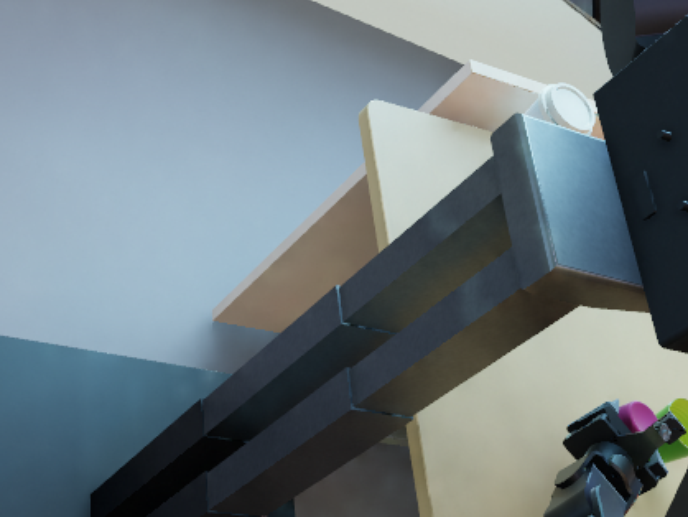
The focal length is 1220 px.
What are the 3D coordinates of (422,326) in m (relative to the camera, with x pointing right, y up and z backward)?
(0.071, -0.063, -1.117)

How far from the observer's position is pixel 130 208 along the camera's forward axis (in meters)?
2.332

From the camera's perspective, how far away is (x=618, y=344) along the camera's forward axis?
5.690ft

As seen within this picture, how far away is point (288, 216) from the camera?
2.552 meters

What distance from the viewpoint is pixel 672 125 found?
1026 mm

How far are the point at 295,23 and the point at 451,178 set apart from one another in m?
1.265

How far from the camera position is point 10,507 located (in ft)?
5.369

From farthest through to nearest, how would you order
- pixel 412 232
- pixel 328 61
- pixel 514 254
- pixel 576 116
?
pixel 328 61 → pixel 576 116 → pixel 412 232 → pixel 514 254

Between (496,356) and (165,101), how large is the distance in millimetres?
1545

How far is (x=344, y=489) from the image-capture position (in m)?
2.286

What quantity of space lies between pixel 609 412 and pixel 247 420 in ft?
1.392

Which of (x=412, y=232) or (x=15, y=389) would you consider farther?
(x=15, y=389)

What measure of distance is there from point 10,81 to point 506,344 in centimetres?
151.0

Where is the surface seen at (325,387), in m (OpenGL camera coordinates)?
(-0.019, -0.131, -1.234)

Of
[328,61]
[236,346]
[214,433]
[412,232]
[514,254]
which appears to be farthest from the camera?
[328,61]

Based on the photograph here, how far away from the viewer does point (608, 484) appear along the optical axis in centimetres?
136.0

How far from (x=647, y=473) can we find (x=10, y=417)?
870 mm

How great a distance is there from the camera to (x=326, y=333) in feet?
4.109

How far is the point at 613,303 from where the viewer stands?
1.029 metres

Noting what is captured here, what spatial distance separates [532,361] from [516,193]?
2.080 ft

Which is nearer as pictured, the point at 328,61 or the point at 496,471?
the point at 496,471

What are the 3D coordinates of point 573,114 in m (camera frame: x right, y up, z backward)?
(0.318, 0.199, -1.710)

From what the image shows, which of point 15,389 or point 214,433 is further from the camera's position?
point 15,389
